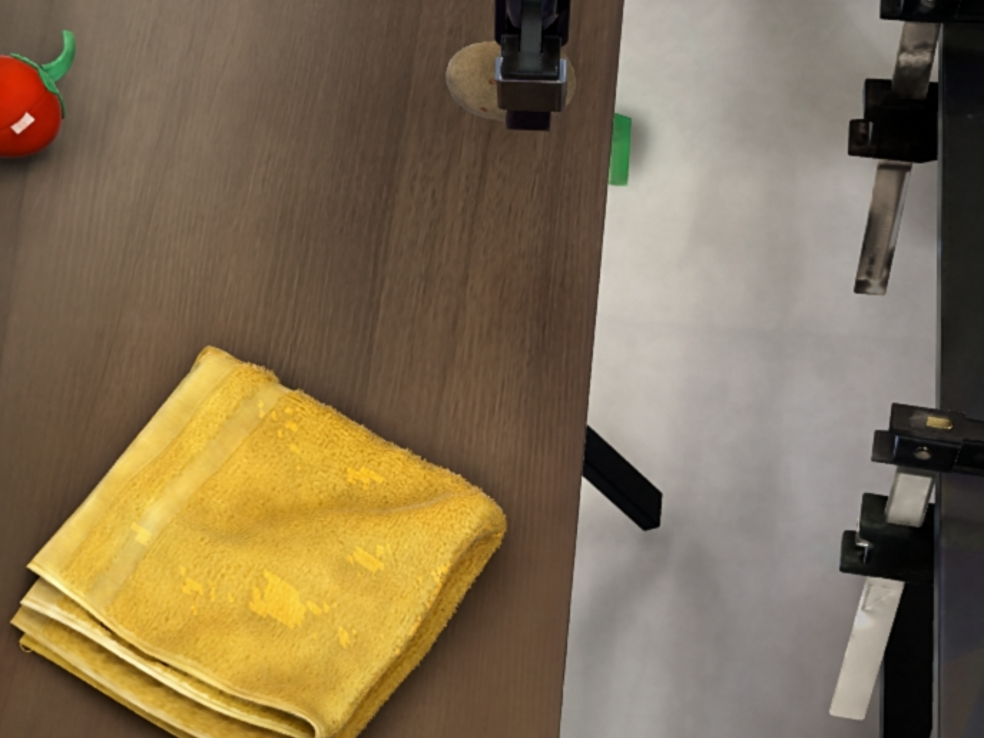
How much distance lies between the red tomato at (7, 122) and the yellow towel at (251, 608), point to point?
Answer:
Roughly 1.0 feet.
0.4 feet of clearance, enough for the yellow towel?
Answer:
no
